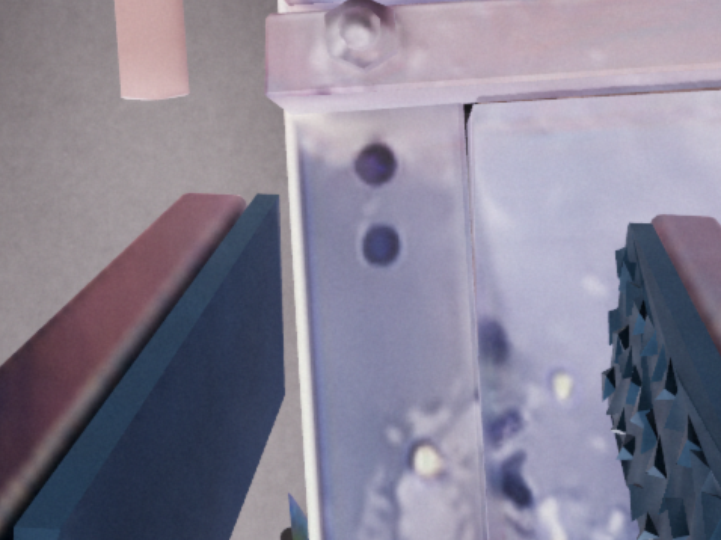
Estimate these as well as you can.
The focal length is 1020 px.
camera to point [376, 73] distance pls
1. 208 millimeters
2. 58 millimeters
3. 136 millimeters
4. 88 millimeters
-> 1. 208 millimeters
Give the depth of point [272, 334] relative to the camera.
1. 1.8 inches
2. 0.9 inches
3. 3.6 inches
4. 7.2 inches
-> 3. 3.6 inches
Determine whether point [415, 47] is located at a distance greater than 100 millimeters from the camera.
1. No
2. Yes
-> 2. Yes
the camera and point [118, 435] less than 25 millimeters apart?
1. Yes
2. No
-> 2. No
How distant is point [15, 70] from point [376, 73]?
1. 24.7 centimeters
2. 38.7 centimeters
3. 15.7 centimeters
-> 2. 38.7 centimeters
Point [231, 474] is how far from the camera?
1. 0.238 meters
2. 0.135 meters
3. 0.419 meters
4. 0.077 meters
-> 4. 0.077 meters
